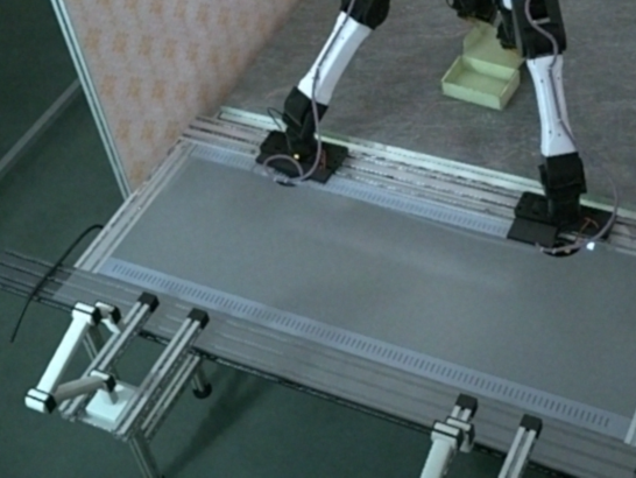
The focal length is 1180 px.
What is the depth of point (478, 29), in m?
2.845
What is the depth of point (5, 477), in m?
3.056
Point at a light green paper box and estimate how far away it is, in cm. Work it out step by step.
Pixel: (477, 49)
Endpoints: (461, 56), (517, 87)
Apparent size = √((517 − 461)² + (87 − 56)²) = 64 px
Actual size ≈ 15.7 cm
Depth = focal length × actual size ÷ apparent size = 1180 × 15.7 ÷ 64 = 289.5 cm
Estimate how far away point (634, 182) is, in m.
2.481
